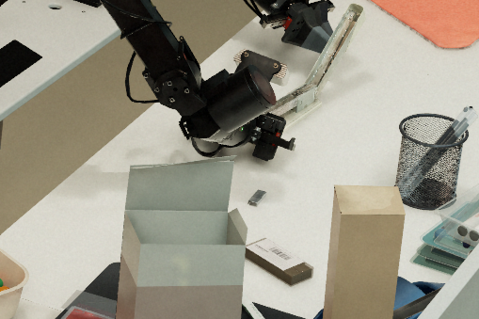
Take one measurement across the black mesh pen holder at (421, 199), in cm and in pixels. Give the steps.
Physical size ≈ 13.0 cm
Edge pixels: (427, 210), (435, 113)
Size in the image = √((435 - 427)² + (210 - 113)²) = 97 px
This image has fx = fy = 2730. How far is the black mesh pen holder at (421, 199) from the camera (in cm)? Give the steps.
Depth = focal length · physical size / size in the image = 2730 · 13.0 / 97 = 365.9 cm
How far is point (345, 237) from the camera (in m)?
2.95
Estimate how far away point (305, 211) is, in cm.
353.5
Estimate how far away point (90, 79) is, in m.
5.47
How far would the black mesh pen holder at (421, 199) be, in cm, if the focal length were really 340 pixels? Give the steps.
Depth = focal length · physical size / size in the image = 340 · 13.0 / 97 = 45.6 cm
